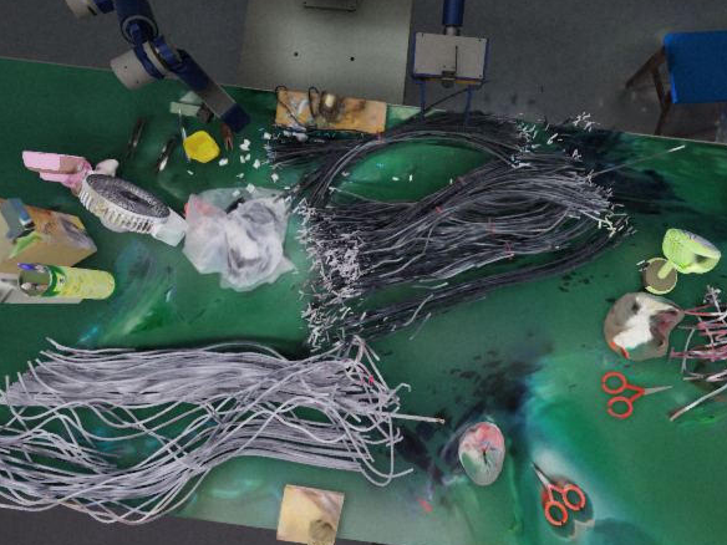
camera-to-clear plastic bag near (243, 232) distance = 1.25 m
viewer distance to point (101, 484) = 1.26 m
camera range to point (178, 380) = 1.25 m
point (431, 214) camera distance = 1.11 m
